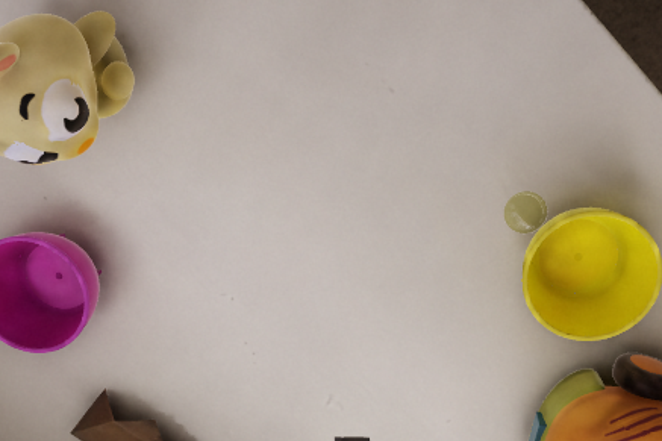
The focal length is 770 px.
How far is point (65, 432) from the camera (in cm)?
43.0
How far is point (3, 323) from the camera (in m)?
0.385
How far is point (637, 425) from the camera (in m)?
0.335
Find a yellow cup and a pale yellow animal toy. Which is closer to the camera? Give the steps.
Yellow cup: at (606, 249), depth ≈ 36.0 cm
Pale yellow animal toy: at (46, 115), depth ≈ 27.9 cm
Comparison: 27.9 < 36.0
Closer to the camera: pale yellow animal toy
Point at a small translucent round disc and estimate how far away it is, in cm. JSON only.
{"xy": [517, 211], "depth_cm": 35.5}
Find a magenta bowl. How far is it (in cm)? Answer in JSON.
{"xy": [64, 312], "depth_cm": 40.3}
